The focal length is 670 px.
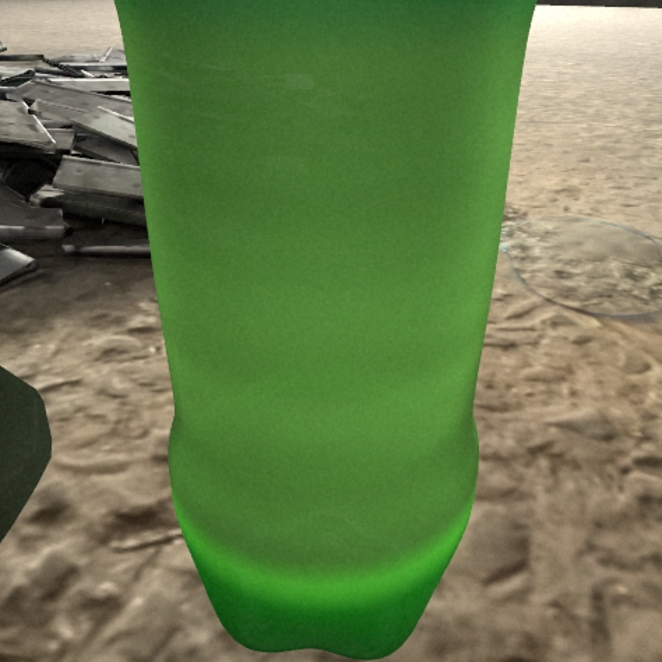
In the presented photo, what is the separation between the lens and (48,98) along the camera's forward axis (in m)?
0.504

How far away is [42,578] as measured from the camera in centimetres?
19.7

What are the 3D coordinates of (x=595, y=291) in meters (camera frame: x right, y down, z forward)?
(0.144, -0.022, 0.363)

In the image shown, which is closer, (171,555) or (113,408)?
(171,555)

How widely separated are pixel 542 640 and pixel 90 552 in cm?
13.4

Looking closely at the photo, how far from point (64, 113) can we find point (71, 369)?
0.247 metres

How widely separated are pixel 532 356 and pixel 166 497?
173 millimetres

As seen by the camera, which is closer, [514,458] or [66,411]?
[514,458]

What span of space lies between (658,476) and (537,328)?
0.349 ft

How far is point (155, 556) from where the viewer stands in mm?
204

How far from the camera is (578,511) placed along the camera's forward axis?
221mm

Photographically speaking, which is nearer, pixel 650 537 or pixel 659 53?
pixel 650 537

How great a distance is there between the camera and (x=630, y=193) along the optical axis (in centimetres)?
50.8

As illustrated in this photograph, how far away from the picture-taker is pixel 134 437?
0.830ft

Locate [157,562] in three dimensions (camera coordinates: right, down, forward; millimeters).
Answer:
(-52, 70, 202)

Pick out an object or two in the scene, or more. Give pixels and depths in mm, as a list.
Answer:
- hinge (2,130): 402 mm
- green bottle (387,233): 107 mm

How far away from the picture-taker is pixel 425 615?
187mm

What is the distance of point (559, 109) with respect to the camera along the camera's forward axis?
0.769 meters
